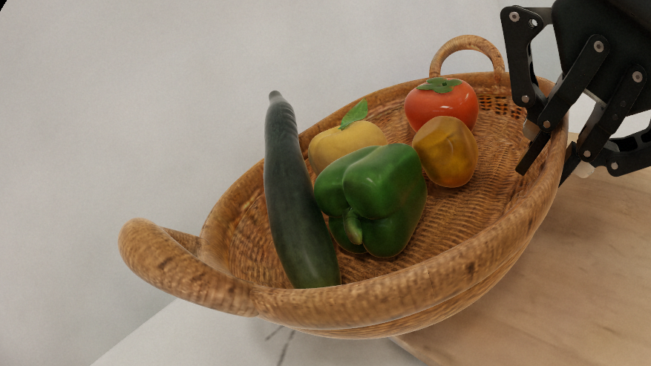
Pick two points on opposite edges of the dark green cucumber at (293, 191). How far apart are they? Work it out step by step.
Physical size ≈ 3.6 cm
Edges: (265, 199), (312, 186)
Size in pixels = √((312 − 265)² + (199 − 186)²) = 49 px
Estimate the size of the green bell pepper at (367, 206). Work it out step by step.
Physical size ≈ 8.1 cm
Edges: (328, 224), (425, 180)
Size in pixels = √((425 − 328)² + (224 − 180)²) = 107 px
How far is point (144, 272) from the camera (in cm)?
8.5
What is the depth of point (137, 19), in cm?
28.5
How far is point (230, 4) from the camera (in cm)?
36.3
